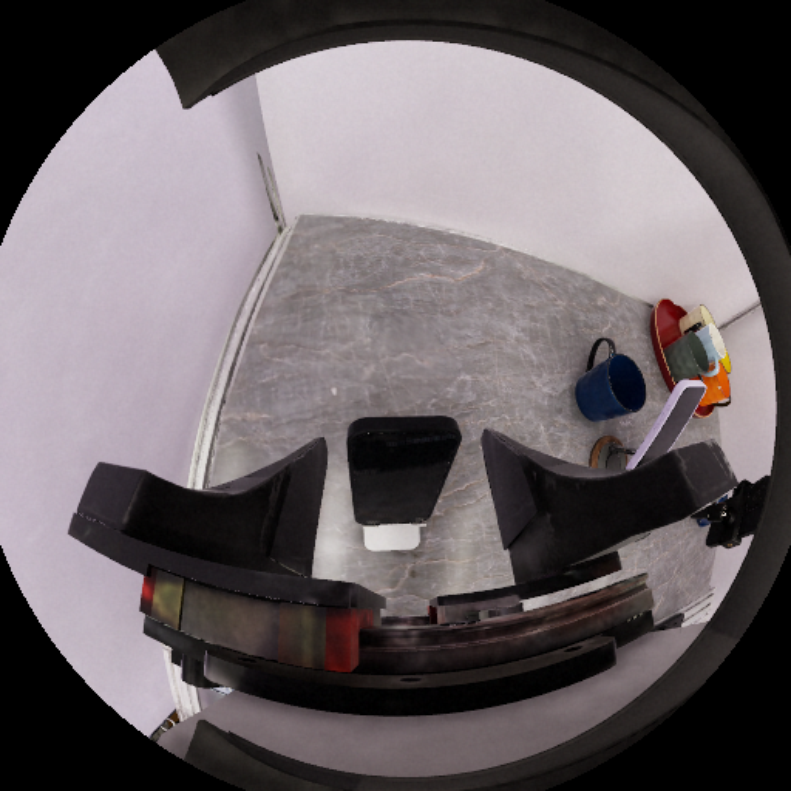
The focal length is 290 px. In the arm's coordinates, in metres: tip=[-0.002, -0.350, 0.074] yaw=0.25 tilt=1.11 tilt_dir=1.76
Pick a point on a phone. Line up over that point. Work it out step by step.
Phone: pixel (654, 447)
Going straight down, the gripper lands at: (395, 441)
Offset right in the picture ≈ 0.332 m
Offset up in the picture ≈ -0.028 m
Picture right, in the arm's axes = (cos(yaw), sin(yaw)) = (cos(0.25), sin(0.25)) = (0.969, 0.247)
Picture up, in the arm's axes = (-sin(yaw), cos(yaw)) = (-0.247, 0.969)
Move = offset right × picture right + offset up × picture up = 0.332 × (0.969, 0.247) + (-0.028) × (-0.247, 0.969) = (0.329, 0.055) m
New position = tip + move = (-0.002, -0.350) + (0.329, 0.055) = (0.327, -0.295) m
Length of the move = √(0.329² + 0.055²) = 0.334 m
Lined up before moving (within 0.02 m)? 0.334 ≥ 0.02, so no
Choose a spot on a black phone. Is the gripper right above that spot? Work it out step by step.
Black phone: pixel (387, 461)
Going straight down, the gripper lands at: (395, 441)
Offset right in the picture ≈ -0.004 m
Offset up in the picture ≈ -0.011 m
Picture right, in the arm's axes = (cos(yaw), sin(yaw)) = (cos(0.25), sin(0.25)) = (0.969, 0.247)
Picture up, in the arm's axes = (-sin(yaw), cos(yaw)) = (-0.247, 0.969)
Move = offset right × picture right + offset up × picture up = -0.004 × (0.969, 0.247) + (-0.011) × (-0.247, 0.969) = (-0.001, -0.012) m
New position = tip + move = (-0.002, -0.350) + (-0.001, -0.012) = (-0.003, -0.362) m
Length of the move = √((-0.001)² + (-0.012)²) = 0.012 m
Lined up (within 0.02 m)? 0.012 < 0.02, so yes
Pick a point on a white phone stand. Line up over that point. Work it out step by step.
White phone stand: pixel (403, 533)
Going straight down, the gripper lands at: (395, 441)
Offset right in the picture ≈ 0.021 m
Offset up in the picture ≈ -0.093 m
Picture right, in the arm's axes = (cos(yaw), sin(yaw)) = (cos(0.25), sin(0.25)) = (0.969, 0.247)
Picture up, in the arm's axes = (-sin(yaw), cos(yaw)) = (-0.247, 0.969)
Move = offset right × picture right + offset up × picture up = 0.021 × (0.969, 0.247) + (-0.093) × (-0.247, 0.969) = (0.043, -0.085) m
New position = tip + move = (-0.002, -0.350) + (0.043, -0.085) = (0.041, -0.435) m
Length of the move = √(0.043² + (-0.085)²) = 0.095 m
Lined up before moving (within 0.02 m)? 0.095 ≥ 0.02, so no
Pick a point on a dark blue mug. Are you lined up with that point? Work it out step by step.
Dark blue mug: pixel (598, 402)
Going straight down, the gripper lands at: (395, 441)
Offset right in the picture ≈ 0.299 m
Offset up in the picture ≈ 0.048 m
Picture right, in the arm's axes = (cos(yaw), sin(yaw)) = (cos(0.25), sin(0.25)) = (0.969, 0.247)
Picture up, in the arm's axes = (-sin(yaw), cos(yaw)) = (-0.247, 0.969)
Move = offset right × picture right + offset up × picture up = 0.299 × (0.969, 0.247) + 0.048 × (-0.247, 0.969) = (0.278, 0.120) m
New position = tip + move = (-0.002, -0.350) + (0.278, 0.120) = (0.276, -0.230) m
Length of the move = √(0.278² + 0.120²) = 0.303 m
Lined up (within 0.02 m)? 0.303 ≥ 0.02, so no
